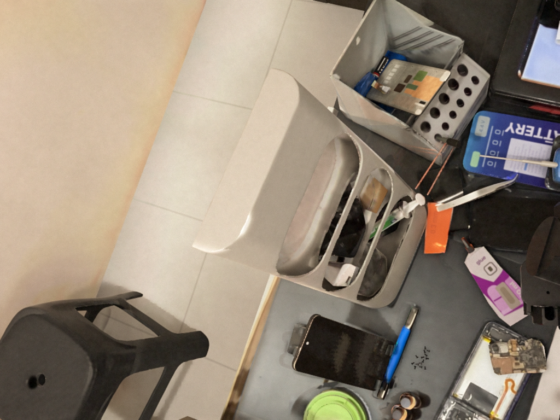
### How far does the phone housing at pixel (496, 402) lie from the point of view of this shot, in m? Answer in a sentence.
The estimated depth of the phone housing at pixel (496, 402) from the camera is 0.685m.

### Based on this photo, what's the distance between the spot at (491, 143) and the blue screwdriver at pixel (390, 367), in m? Answer in a sentence.
Between the spot at (491, 143) and the blue screwdriver at pixel (390, 367), the distance is 0.353m.

### How far away does the organizer at pixel (285, 218) sit from the point where this was shot, in m? Answer in a sentence.
Relative to the camera, the organizer at pixel (285, 218) sits at a depth of 0.480m.

### Depth estimate for the spot at (161, 11), please. In m, please. Answer in a sentence.
The distance from the camera to the spot at (161, 11) comes out to 1.630m.

### Tell me the distance from the viewpoint to the circuit board at pixel (528, 361). In m, please. Answer in a sentence.
In camera coordinates, the circuit board at pixel (528, 361) has a depth of 0.679m.

### depth from camera for the purple glue tube at pixel (495, 293)
In m, please. Answer in a sentence.
Judging by eye, the purple glue tube at pixel (495, 293) is 0.703m from the camera.

### Tell me how far into the scene the spot at (524, 173) sits, measured from the camera. In m, please. Answer in a sentence.
The distance from the camera to the spot at (524, 173) comes out to 0.724m.

### Would you say the blue screwdriver at pixel (390, 367) lies more than 0.53m from where the camera is? (Y/N)
Y.

